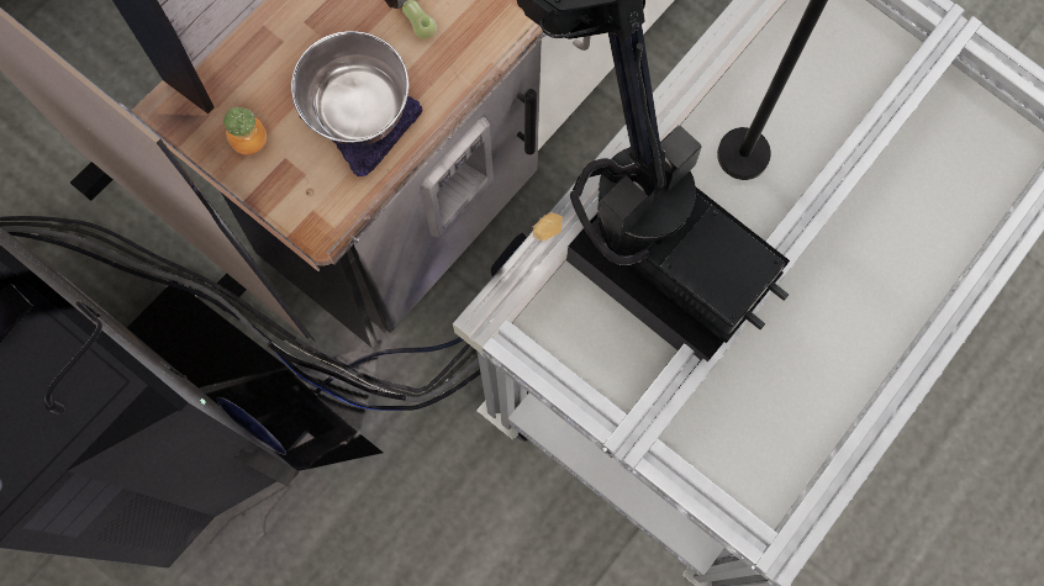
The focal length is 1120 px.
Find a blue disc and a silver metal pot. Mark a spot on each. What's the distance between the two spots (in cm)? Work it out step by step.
Blue disc: pixel (262, 437), depth ≈ 133.8 cm
Silver metal pot: pixel (351, 105), depth ≈ 117.8 cm
Offset across the image ≈ 39.0 cm
Depth offset = 133.8 - 117.8 = 16.0 cm
Distance = sqrt(offset across the image^2 + depth offset^2) = sqrt(39.0^2 + 16.0^2) = 42.2 cm
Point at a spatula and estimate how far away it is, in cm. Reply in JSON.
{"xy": [415, 12], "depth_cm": 120.8}
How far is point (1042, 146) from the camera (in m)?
1.316
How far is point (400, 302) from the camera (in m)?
1.577
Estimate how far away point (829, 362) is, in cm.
122.9
